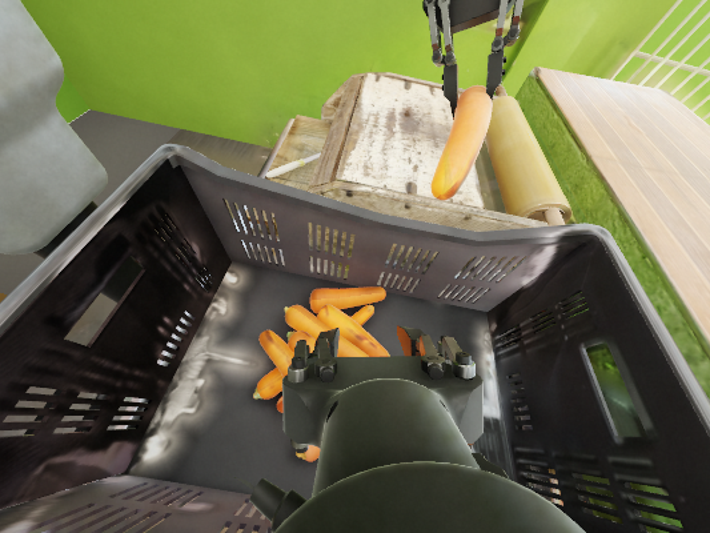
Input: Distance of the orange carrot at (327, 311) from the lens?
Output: 41.1 cm.
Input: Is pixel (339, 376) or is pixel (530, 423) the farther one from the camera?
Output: Pixel (530, 423).
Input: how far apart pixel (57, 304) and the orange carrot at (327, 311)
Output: 29.5 cm.
